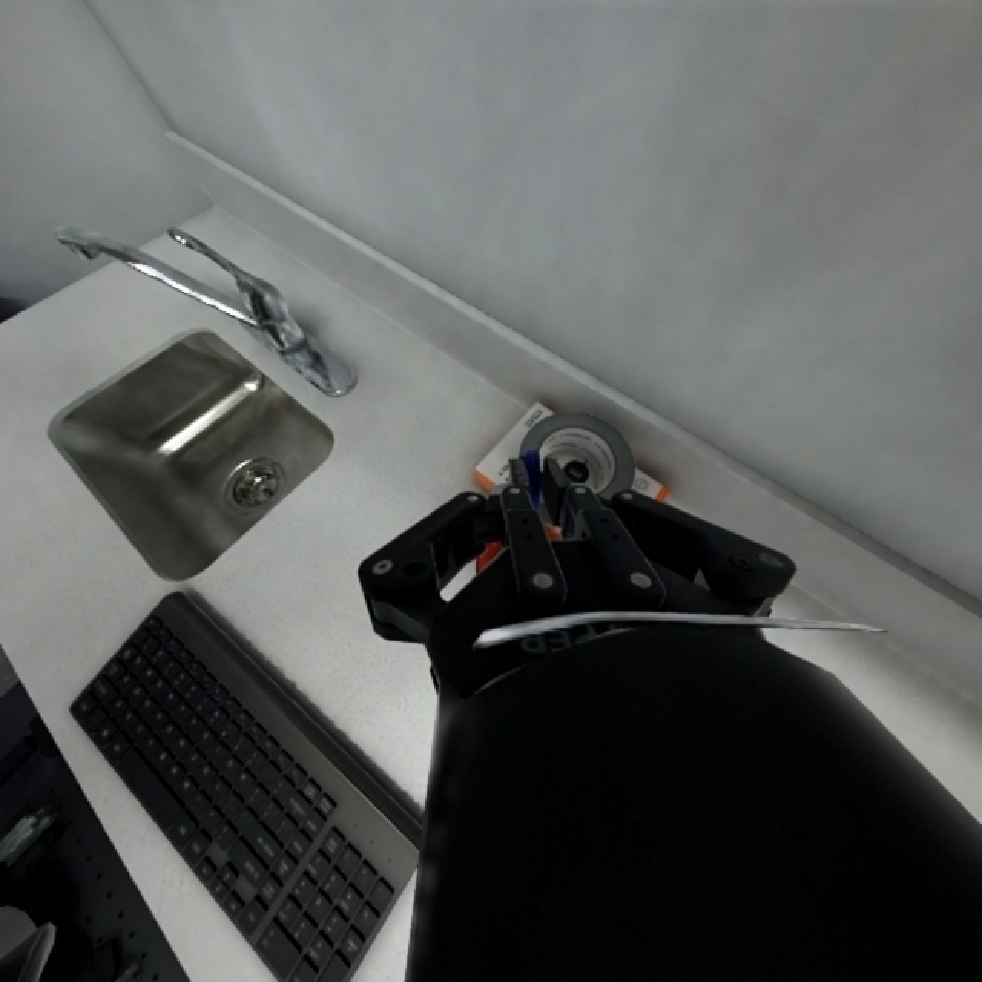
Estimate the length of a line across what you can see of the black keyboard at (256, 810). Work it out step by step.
Physical size ≈ 36.0 cm
Opposite edges: (107, 662), (378, 932)
Size in the image = √((378 - 107)² + (932 - 662)²) = 383 px
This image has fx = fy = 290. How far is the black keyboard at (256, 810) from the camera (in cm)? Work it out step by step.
Distance from the camera = focal length · physical size / size in the image = 290 · 36.0 / 383 = 27.3 cm
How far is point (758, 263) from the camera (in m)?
0.17
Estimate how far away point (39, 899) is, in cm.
33.6
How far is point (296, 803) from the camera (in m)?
0.26
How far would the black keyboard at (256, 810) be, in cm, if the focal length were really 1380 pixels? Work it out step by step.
Distance from the camera = focal length · physical size / size in the image = 1380 · 36.0 / 383 = 129.7 cm
